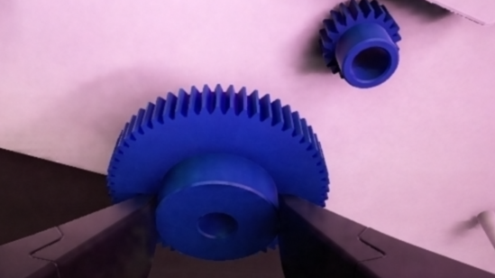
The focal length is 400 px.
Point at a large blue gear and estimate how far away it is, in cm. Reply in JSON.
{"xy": [237, 141], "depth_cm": 9.9}
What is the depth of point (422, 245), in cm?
19.9
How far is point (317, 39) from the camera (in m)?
0.126
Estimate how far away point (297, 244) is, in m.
0.085
